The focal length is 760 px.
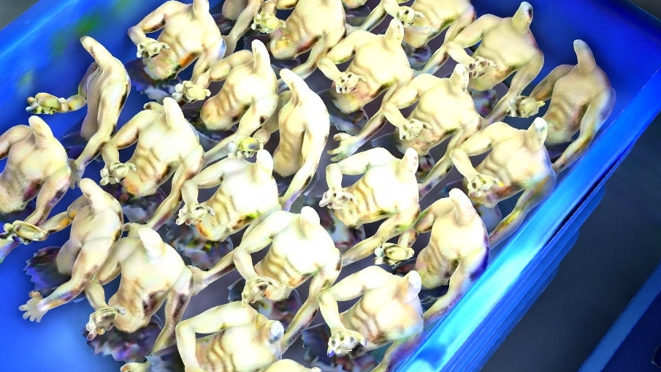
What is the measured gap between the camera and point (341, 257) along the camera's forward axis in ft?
2.01

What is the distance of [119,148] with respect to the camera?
667 mm

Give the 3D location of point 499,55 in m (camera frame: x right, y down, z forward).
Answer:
(0.154, -0.119, 0.694)

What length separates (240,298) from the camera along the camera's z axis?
61.8 centimetres

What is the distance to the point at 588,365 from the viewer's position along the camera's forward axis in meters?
0.97

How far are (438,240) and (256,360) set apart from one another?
0.17m

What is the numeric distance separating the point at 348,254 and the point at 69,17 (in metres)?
0.31

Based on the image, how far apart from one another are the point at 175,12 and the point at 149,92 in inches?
3.16

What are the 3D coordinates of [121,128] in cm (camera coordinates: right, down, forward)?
(-18.2, -5.0, 66.5)

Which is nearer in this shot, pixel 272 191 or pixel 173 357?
pixel 173 357

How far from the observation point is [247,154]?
652 millimetres

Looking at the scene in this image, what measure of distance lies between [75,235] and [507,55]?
0.41m

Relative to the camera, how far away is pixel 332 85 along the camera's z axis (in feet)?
2.32

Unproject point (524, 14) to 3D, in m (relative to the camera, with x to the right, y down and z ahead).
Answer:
(0.174, -0.154, 0.679)

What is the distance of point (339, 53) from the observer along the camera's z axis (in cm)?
69.4

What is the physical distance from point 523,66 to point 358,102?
0.15m

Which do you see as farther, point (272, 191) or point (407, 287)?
point (272, 191)

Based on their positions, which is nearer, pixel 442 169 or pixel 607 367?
pixel 442 169

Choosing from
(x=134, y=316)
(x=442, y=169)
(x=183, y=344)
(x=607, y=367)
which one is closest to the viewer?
(x=183, y=344)

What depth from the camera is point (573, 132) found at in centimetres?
67.9

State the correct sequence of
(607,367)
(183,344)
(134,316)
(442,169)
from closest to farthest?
(183,344) → (134,316) → (442,169) → (607,367)

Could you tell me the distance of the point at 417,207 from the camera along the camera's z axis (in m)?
0.64

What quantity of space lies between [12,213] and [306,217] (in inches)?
10.60
